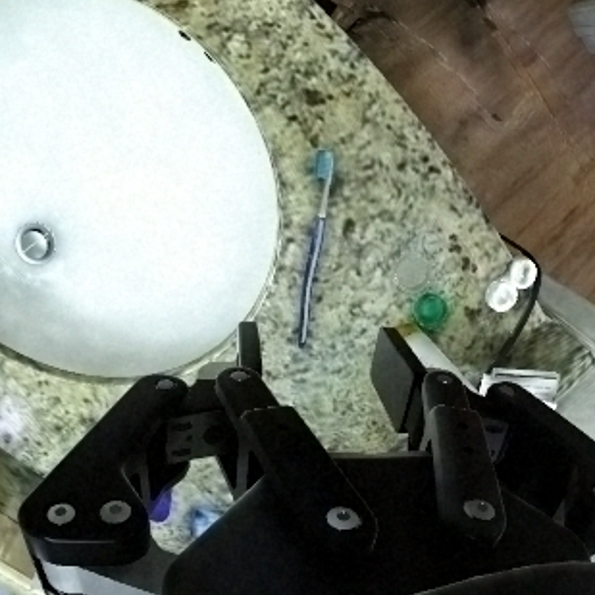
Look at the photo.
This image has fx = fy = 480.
<question>Of the surface at x=164, y=382 and the surface at x=526, y=528, which sits deeper in the scene? Reply in plain English.</question>
<answer>Between the surface at x=164, y=382 and the surface at x=526, y=528, the one lying at greater depth is the surface at x=164, y=382.</answer>
<question>From the camera, how far is the surface at x=210, y=545? A rough figure will do. Reply in plain English.</question>
<answer>In camera coordinates, the surface at x=210, y=545 has a depth of 7 cm.</answer>
<question>Need the camera-distance difference: the surface at x=451, y=368 minus the surface at x=384, y=482. A rough figure will do. Reply in plain English.</question>
<answer>The distance from the camera to the surface at x=451, y=368 minus the distance to the surface at x=384, y=482 comes out to 27 cm.</answer>
<question>In this picture, how far from the camera is the surface at x=62, y=463? A rough figure will do. Reply in plain English.</question>
<answer>The range from the camera to the surface at x=62, y=463 is 8 cm.</answer>
<question>How far away from the viewer does the surface at x=224, y=547 sit? A rough figure will do. Reply in plain English.</question>
<answer>In this image, the depth of the surface at x=224, y=547 is roughly 7 cm.</answer>
